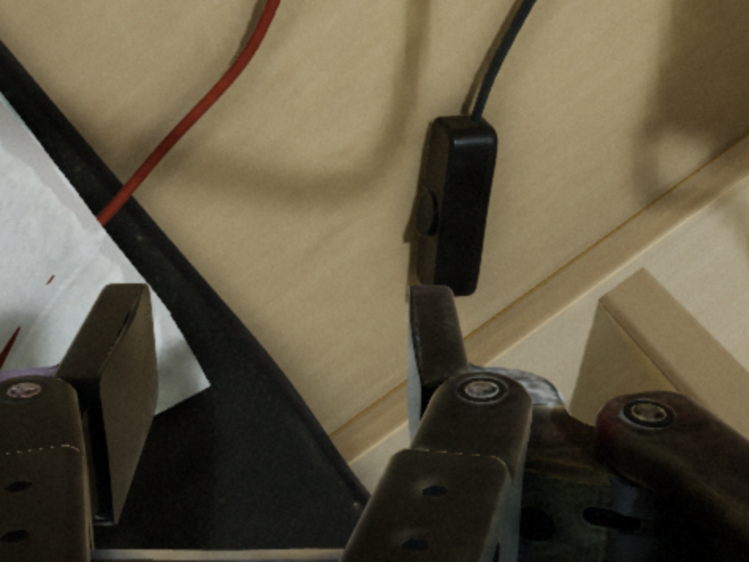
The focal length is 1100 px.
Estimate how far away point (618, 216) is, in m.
0.38
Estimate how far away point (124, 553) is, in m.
0.11
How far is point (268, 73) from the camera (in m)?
0.32
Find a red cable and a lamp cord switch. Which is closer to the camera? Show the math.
Red cable: pixel (258, 34), depth ≈ 29.7 cm
Lamp cord switch: pixel (448, 151), depth ≈ 32.7 cm
Compare the depths: 29.7 < 32.7
Closer to the camera: red cable
